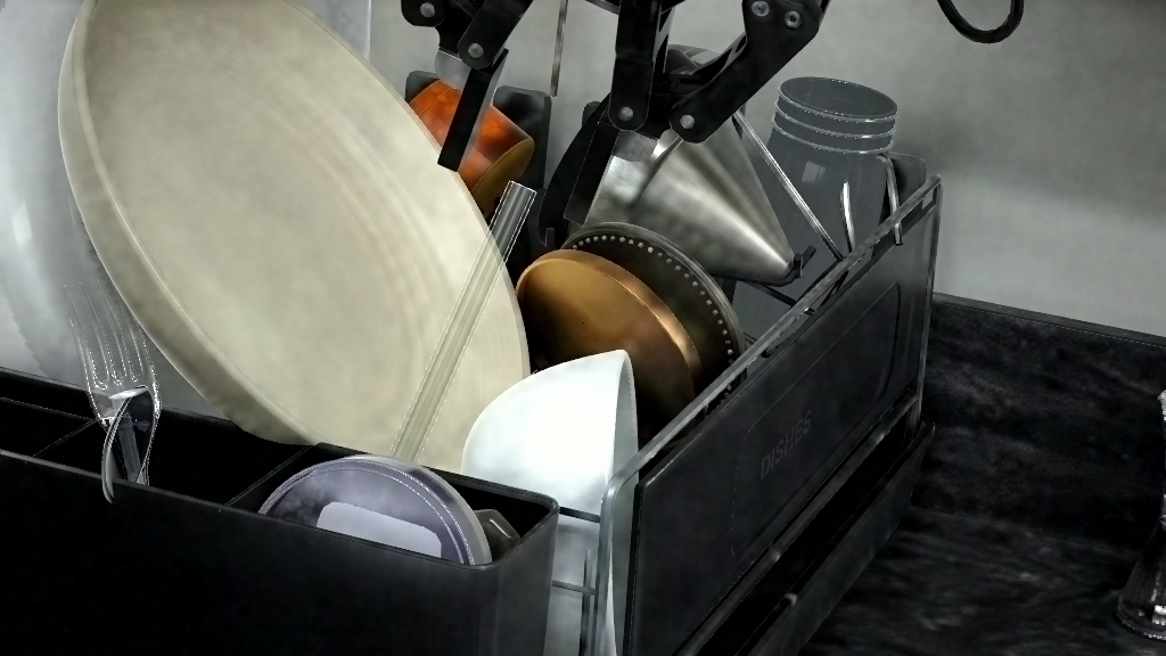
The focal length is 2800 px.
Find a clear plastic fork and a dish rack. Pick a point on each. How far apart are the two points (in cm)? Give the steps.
Clear plastic fork: pixel (101, 388), depth ≈ 93.8 cm
Dish rack: pixel (803, 484), depth ≈ 111.8 cm
Offset across the image ≈ 25.3 cm
Depth offset = 111.8 − 93.8 = 18.0 cm
Distance = √(offset across the image² + depth offset²) = √(25.3² + 18.0²) = 31.0 cm
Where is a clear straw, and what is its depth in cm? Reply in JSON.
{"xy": [518, 197], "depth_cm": 89.7}
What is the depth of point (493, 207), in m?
1.234
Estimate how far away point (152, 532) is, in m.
0.893
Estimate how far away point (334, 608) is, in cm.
87.4
